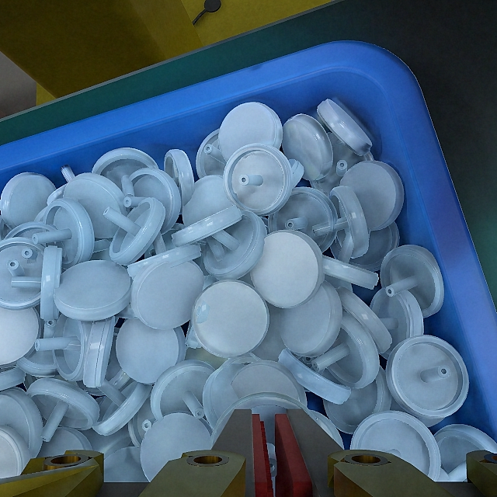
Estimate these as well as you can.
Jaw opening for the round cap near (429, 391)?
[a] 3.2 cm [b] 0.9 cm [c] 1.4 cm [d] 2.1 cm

a

